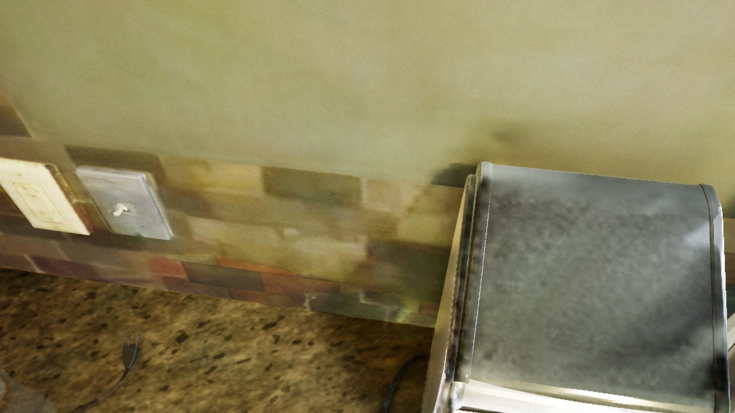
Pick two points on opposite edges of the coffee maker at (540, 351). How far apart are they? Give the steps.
Actual size ~ 22.1 cm
Endpoints: (435, 329), (729, 391)
Apparent size = sqrt((729 - 435)**2 + (391 - 329)**2) = 300 px
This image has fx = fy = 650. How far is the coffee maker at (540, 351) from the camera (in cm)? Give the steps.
Distance = focal length * actual size / apparent size = 650 * 22.1 / 300 = 47.9 cm
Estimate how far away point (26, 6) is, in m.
0.510
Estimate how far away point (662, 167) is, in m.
0.534
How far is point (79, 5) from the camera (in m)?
0.500
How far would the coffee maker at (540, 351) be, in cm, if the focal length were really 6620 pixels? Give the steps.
Distance = focal length * actual size / apparent size = 6620 * 22.1 / 300 = 487.7 cm
